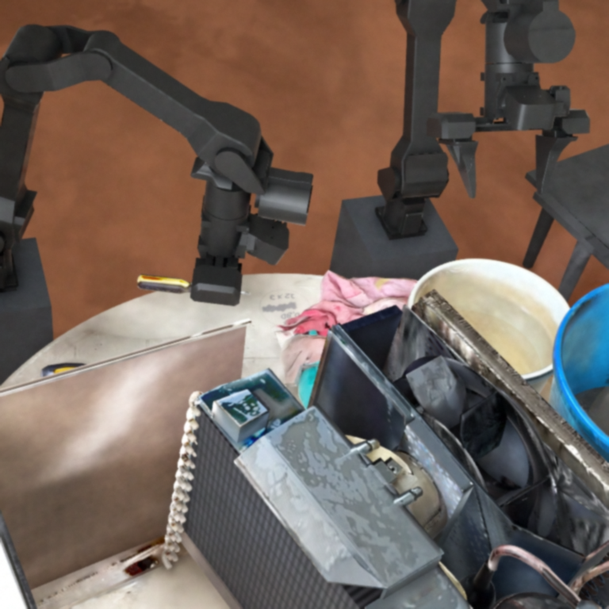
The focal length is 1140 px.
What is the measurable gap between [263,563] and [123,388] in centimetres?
21.4

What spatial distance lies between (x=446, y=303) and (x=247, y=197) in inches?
11.99

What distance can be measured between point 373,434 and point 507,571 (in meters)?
0.198

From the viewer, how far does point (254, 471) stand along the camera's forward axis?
97.5 cm

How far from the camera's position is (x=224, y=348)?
3.588 feet

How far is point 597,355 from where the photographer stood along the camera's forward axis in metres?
1.358

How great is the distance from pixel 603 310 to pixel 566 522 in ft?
0.897

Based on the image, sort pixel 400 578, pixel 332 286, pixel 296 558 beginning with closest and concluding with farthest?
1. pixel 400 578
2. pixel 296 558
3. pixel 332 286

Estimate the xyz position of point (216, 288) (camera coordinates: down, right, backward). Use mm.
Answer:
(-20, -109, -1397)

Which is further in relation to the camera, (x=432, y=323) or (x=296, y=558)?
(x=432, y=323)

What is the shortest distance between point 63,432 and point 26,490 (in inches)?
3.33

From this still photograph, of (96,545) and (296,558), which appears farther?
(96,545)

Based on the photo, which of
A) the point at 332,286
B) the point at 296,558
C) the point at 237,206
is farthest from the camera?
the point at 332,286

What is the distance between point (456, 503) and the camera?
42.82 inches

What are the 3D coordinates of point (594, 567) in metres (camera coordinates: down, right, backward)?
(0.245, 0.270, -1.056)

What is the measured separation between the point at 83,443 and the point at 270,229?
461 mm

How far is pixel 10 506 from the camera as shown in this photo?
1105 mm

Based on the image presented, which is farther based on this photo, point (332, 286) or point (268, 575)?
point (332, 286)

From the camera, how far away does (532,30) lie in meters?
1.223

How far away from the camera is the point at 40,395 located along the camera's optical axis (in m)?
1.005

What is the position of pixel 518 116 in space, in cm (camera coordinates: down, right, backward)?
(-21.0, 23.9, -126.4)

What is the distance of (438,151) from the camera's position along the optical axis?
5.315ft

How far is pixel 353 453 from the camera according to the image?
99.3 centimetres
